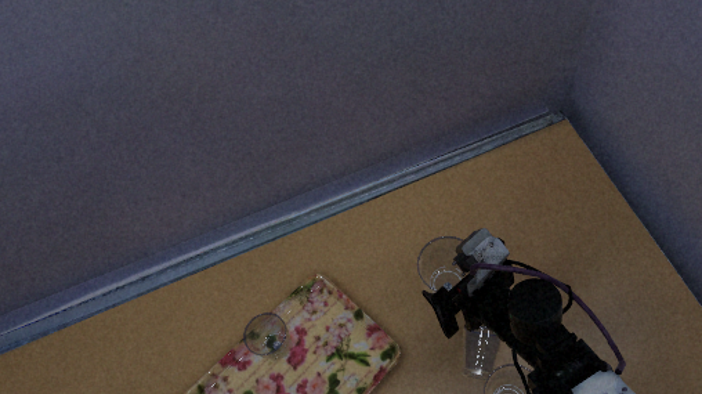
Planning a pinch grasp: is the small clear cup at <267, 338> narrower than the 1 inch finger gap?
[A] No
[B] Yes
Answer: A
distance camera the small clear cup at <267, 338>
[A] 22 inches
[B] 36 inches
Answer: B
